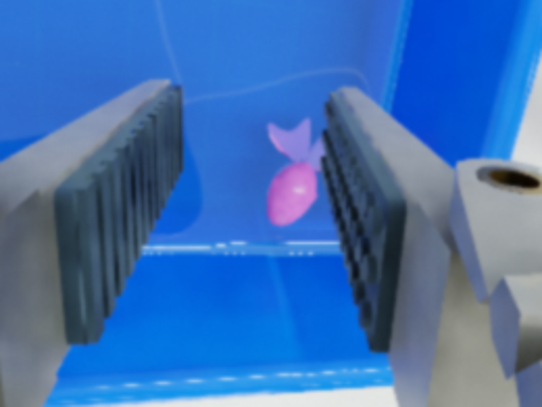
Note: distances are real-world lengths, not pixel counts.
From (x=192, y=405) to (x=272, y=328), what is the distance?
0.440 ft

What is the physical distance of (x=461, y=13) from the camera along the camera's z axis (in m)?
0.118

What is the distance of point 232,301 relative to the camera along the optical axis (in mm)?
155

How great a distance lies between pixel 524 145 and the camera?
22.1 cm

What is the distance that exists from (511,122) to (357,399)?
20.9 centimetres

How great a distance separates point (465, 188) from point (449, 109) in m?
0.099

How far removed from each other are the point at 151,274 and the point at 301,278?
0.166 feet

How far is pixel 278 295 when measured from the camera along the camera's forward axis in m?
0.160

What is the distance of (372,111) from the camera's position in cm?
7.9

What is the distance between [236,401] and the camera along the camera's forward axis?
0.868 ft

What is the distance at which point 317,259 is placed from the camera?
0.599 ft

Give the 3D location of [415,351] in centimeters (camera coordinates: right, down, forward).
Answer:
(1.4, 1.3, 4.7)

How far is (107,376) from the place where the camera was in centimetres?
13.0

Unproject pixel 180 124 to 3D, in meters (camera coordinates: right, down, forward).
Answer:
(-0.019, -0.017, 0.097)

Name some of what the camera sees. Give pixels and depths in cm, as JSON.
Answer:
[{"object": "pink toy fish", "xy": [282, 203], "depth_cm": 16.5}]
